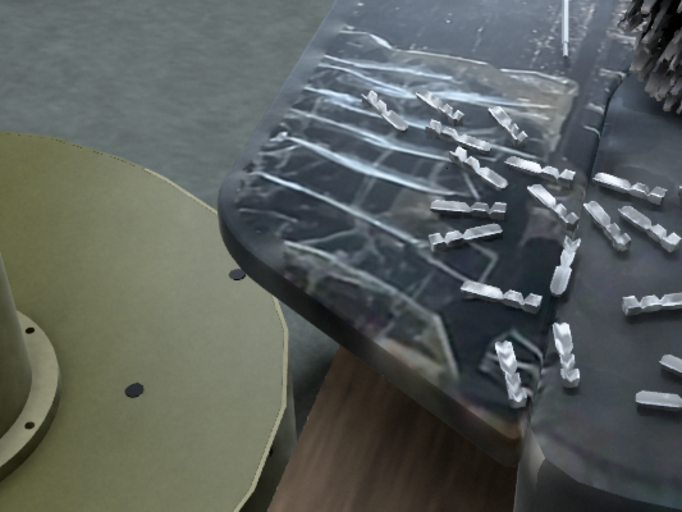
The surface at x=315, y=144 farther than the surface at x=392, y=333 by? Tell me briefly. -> That's about 0.049 metres.
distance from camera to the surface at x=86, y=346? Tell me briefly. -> 0.844 metres from the camera.
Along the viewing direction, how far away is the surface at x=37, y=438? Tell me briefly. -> About 0.774 metres.
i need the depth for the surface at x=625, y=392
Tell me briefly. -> 0.226 metres, roughly.
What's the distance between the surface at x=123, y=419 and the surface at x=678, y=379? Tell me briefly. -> It's about 0.606 metres.
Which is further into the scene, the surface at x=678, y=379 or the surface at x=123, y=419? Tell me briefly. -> That would be the surface at x=123, y=419.
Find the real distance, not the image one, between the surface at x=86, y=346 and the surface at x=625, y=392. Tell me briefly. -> About 0.661 metres.
